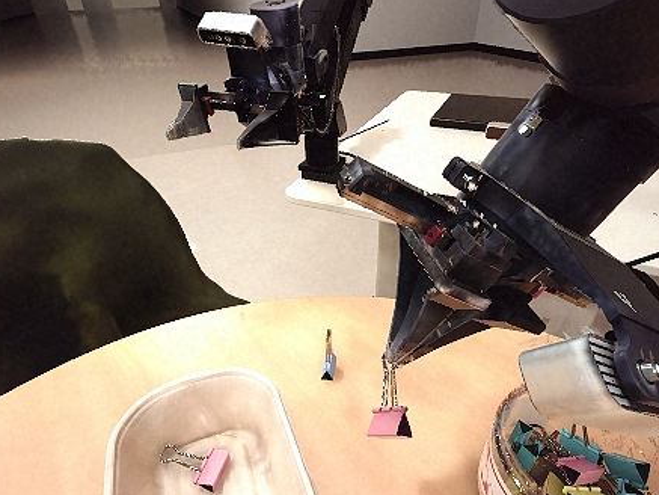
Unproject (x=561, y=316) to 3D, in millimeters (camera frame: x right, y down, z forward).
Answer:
(434, 129, 756)

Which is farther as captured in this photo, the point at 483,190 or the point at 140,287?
the point at 140,287

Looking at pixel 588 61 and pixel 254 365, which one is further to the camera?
pixel 254 365

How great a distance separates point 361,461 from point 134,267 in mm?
527

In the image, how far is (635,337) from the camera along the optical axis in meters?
0.121

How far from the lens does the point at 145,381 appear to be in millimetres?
357

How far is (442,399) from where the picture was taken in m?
0.340

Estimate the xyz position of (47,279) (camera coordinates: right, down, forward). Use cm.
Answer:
(-42.3, 4.9, 59.3)

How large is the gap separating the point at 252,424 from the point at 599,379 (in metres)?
0.261

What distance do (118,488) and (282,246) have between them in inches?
68.12

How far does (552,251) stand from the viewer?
145 millimetres

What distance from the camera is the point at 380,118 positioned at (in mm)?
1047

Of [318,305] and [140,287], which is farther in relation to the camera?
[140,287]

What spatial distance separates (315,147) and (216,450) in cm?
52.0

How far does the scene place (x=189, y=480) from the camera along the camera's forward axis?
0.917 ft

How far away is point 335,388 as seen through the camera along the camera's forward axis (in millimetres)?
349

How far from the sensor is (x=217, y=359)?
377mm
